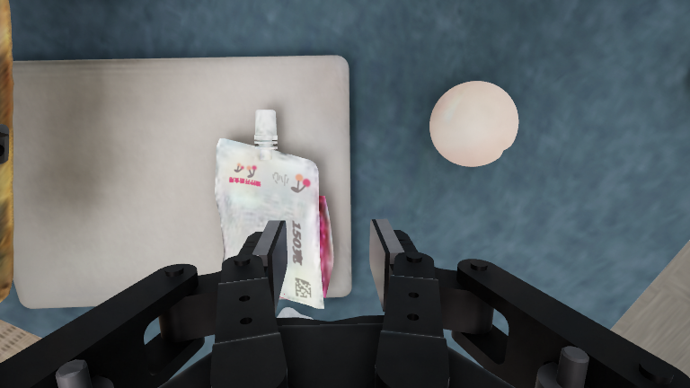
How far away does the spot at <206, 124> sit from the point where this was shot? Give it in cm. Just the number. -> 30.3
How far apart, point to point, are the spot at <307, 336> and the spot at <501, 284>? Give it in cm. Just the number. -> 5.5
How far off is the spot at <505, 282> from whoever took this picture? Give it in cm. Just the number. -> 10.5
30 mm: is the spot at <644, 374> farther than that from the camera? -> yes
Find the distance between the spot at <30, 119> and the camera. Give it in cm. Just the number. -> 29.9
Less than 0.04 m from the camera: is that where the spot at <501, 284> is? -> no
